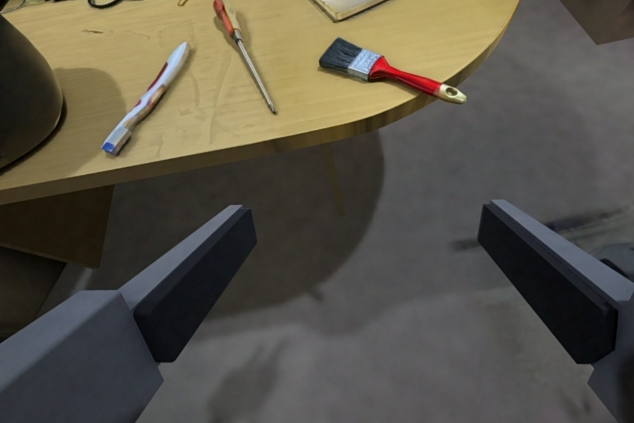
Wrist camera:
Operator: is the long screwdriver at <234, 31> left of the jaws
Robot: Yes
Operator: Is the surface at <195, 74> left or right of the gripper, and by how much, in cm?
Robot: 22.4 cm to the left
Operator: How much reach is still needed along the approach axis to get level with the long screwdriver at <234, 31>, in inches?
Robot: 14.2 in
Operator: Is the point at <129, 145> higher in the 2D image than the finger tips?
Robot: Yes
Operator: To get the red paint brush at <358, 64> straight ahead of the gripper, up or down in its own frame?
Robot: Up
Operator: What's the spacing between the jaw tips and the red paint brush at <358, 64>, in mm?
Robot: 314 mm
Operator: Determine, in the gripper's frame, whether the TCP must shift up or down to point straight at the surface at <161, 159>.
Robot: Down
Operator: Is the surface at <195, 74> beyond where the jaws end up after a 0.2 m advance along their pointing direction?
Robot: Yes
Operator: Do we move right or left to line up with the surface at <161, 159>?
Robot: Left
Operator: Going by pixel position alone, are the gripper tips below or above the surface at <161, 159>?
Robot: Below
